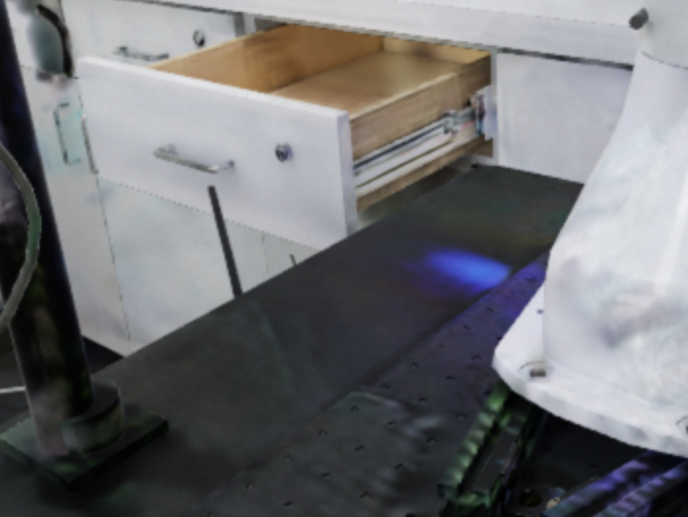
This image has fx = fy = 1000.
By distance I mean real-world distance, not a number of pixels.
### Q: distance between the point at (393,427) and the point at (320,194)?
Approximately 508 mm.

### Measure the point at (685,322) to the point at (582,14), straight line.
Approximately 644 mm.

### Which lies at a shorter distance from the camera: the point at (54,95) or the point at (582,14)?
The point at (582,14).

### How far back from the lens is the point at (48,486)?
Approximately 520 mm.

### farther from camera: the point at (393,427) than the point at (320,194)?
No.

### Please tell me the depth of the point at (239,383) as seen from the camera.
Approximately 591 mm.

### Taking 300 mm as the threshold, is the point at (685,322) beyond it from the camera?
Yes.

